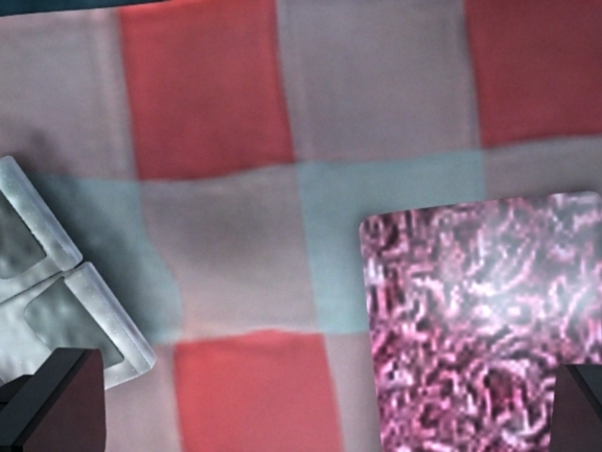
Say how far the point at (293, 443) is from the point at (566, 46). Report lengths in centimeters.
about 11.5 centimeters
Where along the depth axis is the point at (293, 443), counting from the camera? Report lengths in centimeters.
about 21.6 centimeters
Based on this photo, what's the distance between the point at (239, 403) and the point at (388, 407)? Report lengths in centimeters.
about 3.7 centimeters
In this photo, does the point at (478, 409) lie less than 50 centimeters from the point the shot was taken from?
yes
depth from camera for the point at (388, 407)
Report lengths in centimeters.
about 20.7 centimeters
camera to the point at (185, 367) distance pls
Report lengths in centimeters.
about 21.4 centimeters
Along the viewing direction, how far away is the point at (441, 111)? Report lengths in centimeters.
about 19.5 centimeters
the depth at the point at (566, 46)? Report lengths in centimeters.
about 19.1 centimeters
